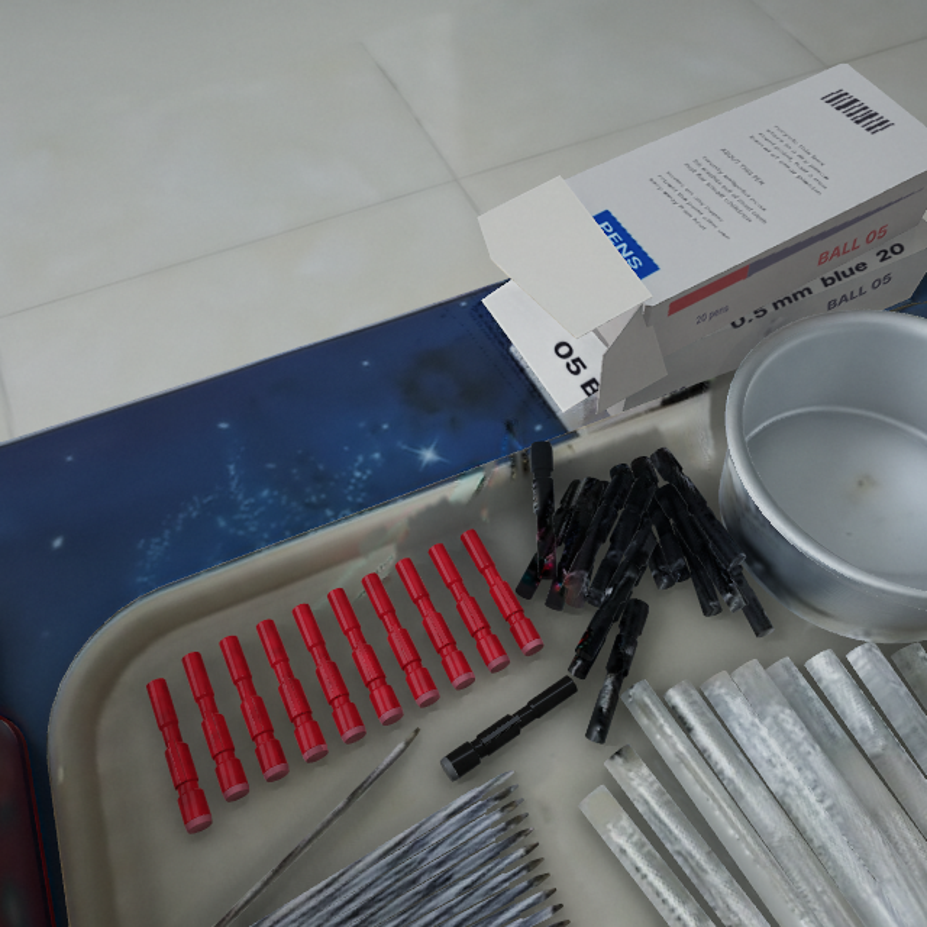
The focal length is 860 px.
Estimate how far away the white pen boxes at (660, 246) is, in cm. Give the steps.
True size ≈ 17.6 cm
Endpoints: (505, 333), (906, 110)
Size in pixels = √((906 - 505)² + (333 - 110)²) = 459 px
Distance = focal length × true size / size in pixels = 860 × 17.6 / 459 = 33.0 cm
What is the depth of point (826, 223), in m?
0.298
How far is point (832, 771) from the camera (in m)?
0.251
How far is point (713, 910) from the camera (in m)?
0.239
